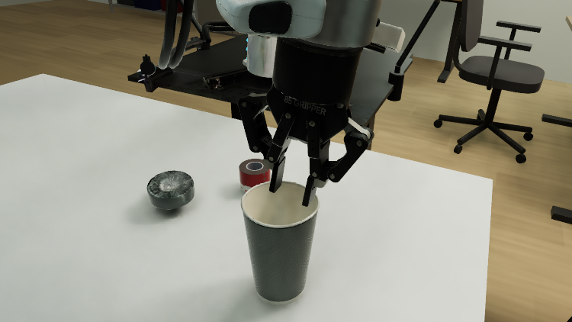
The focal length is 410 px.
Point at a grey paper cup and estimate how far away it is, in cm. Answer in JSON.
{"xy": [269, 235], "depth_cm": 42.8}
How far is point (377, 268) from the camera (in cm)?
56.4
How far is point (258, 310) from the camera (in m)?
0.489
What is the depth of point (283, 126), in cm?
38.8
